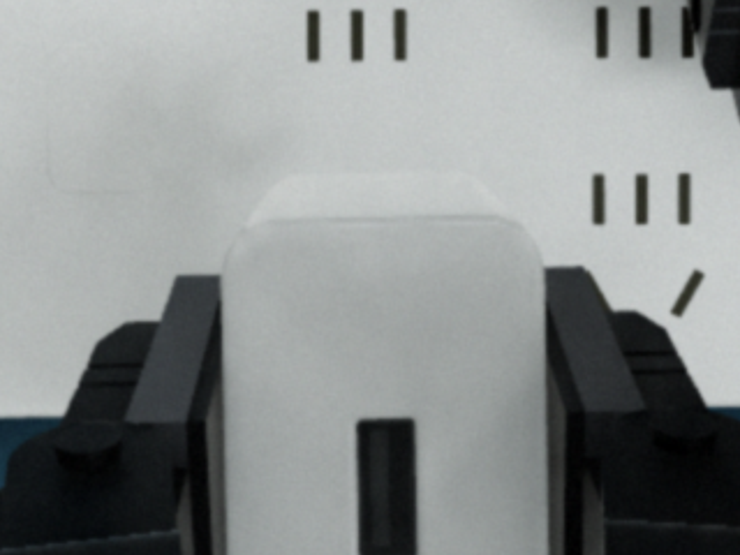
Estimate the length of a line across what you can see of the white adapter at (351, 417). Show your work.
True span ~ 2.8 cm
Edge pixels: (224, 419), (545, 415)
Apparent span = sqrt((545 - 224)**2 + (419 - 415)**2) = 321 px
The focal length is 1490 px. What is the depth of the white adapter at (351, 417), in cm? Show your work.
Distance = focal length * true span / apparent span = 1490 * 2.8 / 321 = 13.0 cm
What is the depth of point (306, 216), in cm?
13.2
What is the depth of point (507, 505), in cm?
13.1
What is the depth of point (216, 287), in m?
0.15
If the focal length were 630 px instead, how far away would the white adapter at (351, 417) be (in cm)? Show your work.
Distance = focal length * true span / apparent span = 630 * 2.8 / 321 = 5.5 cm
